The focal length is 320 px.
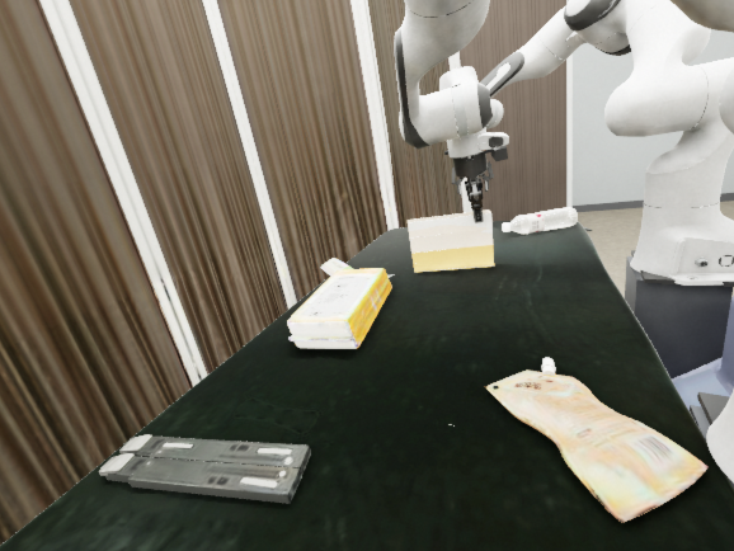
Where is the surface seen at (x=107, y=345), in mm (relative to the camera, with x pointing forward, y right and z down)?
(862, -666, 169)

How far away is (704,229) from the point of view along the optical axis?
593 millimetres

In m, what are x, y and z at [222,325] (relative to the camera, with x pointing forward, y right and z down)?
(1.201, -0.519, 0.165)

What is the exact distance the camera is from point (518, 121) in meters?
1.568

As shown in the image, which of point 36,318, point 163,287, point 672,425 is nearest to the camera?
point 672,425

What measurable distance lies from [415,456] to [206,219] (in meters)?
1.039

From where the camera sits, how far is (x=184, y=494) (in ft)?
1.355

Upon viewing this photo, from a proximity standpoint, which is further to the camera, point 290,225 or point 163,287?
point 290,225

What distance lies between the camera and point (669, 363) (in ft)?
2.321

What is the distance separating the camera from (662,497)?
309mm

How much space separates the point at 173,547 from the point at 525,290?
2.277 feet

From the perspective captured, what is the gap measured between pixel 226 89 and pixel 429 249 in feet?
3.339

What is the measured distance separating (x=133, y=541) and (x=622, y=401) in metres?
0.577

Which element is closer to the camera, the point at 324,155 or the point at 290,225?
the point at 324,155

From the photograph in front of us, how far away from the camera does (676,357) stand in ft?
2.284

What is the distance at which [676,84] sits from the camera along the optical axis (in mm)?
527

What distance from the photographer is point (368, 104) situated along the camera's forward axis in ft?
4.204
